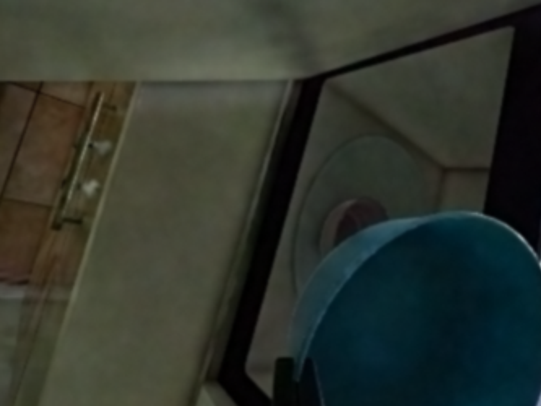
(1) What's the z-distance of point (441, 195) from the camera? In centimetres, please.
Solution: 59.3
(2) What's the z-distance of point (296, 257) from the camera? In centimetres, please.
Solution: 38.8
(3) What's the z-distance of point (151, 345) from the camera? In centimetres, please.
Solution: 36.9
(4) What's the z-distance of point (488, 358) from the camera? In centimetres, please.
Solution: 15.2
